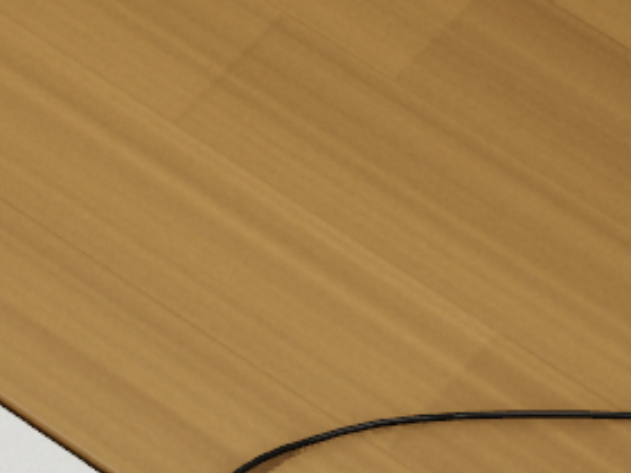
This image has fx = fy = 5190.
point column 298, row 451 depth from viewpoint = 7.8 ft
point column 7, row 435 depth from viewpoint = 7.9 ft
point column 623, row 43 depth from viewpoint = 8.3 ft
